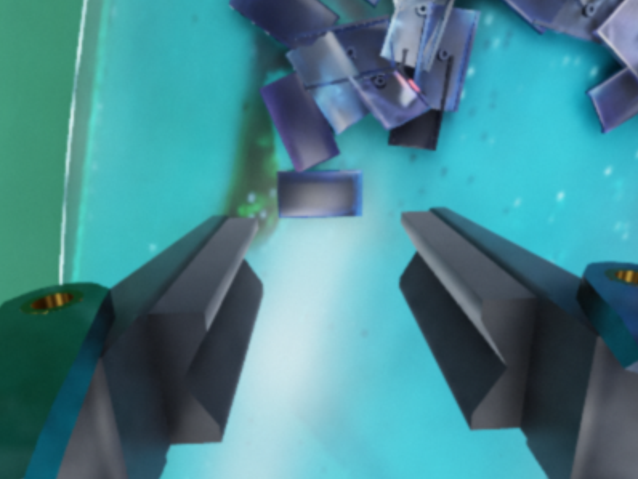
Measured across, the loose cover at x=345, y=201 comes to 1.5 cm.
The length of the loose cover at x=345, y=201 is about 2.7 cm.
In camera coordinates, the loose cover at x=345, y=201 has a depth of 13.2 cm.
